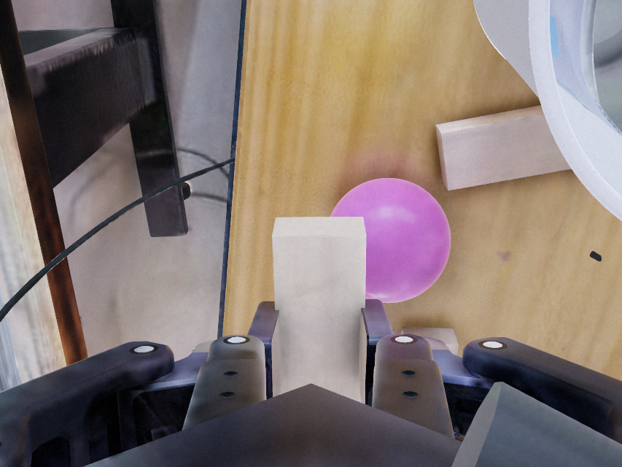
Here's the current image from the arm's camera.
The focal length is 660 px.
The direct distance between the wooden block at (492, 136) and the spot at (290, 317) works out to 12.6 cm.
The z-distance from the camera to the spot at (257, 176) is 28.0 cm.
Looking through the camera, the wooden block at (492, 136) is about 25.6 cm away.
